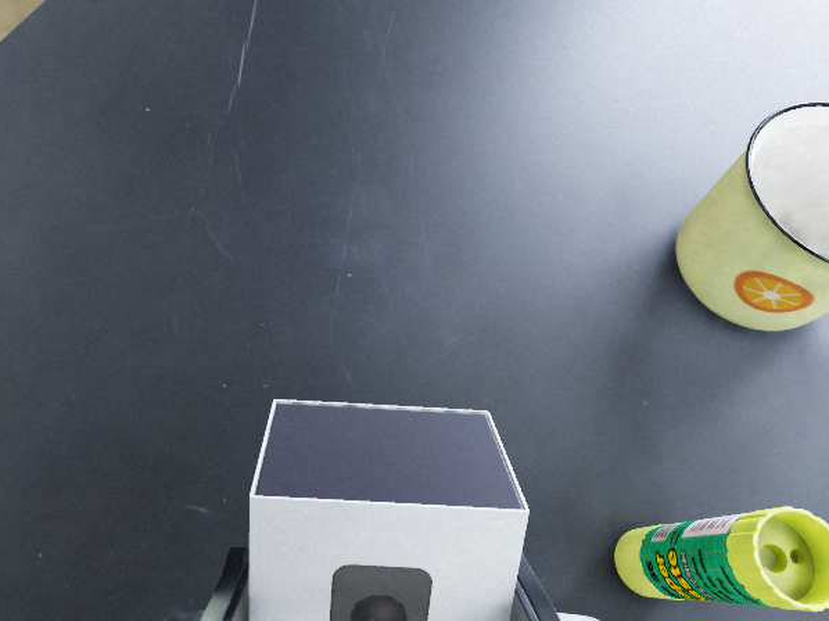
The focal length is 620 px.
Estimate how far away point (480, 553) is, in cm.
14.5
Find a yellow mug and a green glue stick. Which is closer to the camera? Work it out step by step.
Yellow mug: at (796, 208), depth ≈ 36.0 cm
Green glue stick: at (746, 571), depth ≈ 20.0 cm
Depths: 20.0 < 36.0
Closer: green glue stick
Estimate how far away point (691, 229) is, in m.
0.345
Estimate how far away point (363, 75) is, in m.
0.425
